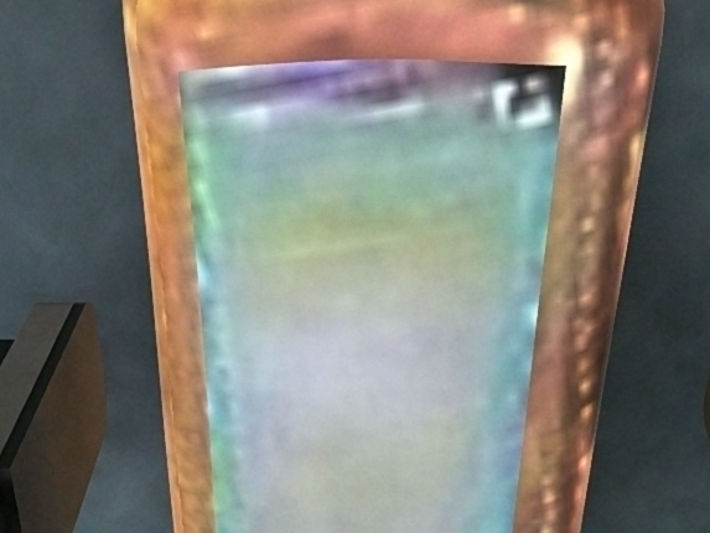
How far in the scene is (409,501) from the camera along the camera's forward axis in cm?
12.5

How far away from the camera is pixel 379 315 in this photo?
0.112 meters

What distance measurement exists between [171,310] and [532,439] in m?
0.049

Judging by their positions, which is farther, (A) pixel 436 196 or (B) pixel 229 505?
(B) pixel 229 505

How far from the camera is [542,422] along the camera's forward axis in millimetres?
123

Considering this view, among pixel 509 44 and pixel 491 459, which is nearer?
pixel 509 44

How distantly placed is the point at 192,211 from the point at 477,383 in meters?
0.041

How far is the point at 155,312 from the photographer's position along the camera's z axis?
4.78 inches

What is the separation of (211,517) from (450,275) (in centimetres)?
5.0

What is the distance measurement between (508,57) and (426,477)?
0.055 meters

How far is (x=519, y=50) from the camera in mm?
100

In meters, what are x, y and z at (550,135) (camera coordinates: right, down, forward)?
(0.021, -0.014, 0.102)

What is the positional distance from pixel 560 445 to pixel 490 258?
0.031 m

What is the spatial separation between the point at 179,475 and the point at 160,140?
4.9cm

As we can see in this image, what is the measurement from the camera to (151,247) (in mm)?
116

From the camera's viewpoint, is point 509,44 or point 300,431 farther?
point 300,431

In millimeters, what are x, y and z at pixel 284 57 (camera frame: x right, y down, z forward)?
(-7, -22, 100)

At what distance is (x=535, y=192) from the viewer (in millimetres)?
106

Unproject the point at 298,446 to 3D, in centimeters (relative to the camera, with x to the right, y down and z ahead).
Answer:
(-0.7, 2.3, 12.1)

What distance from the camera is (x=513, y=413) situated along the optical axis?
0.119 m

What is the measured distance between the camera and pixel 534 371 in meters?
0.119
